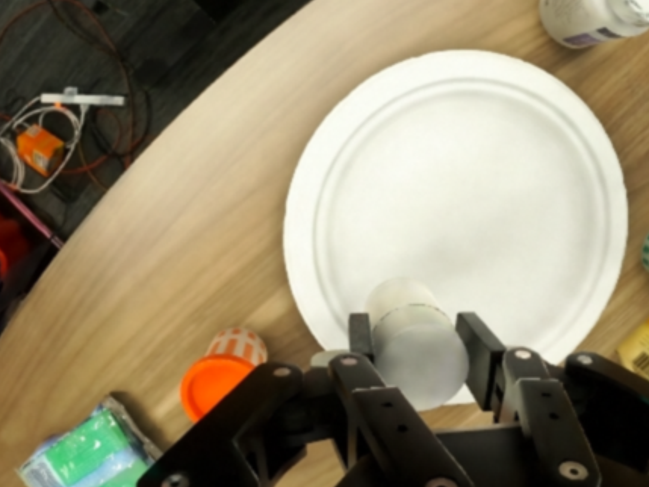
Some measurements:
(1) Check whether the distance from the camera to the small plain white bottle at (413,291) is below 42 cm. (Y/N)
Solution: Y.
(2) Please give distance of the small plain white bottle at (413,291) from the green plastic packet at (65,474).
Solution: Roughly 29.3 cm.
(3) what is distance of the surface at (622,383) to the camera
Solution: Roughly 10.0 cm.
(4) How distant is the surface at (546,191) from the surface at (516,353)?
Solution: Roughly 18.0 cm.
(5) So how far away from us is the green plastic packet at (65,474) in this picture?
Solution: Roughly 27.7 cm.
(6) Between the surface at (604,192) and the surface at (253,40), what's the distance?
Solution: Roughly 117.2 cm.
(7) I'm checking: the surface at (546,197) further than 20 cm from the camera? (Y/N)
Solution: Y.
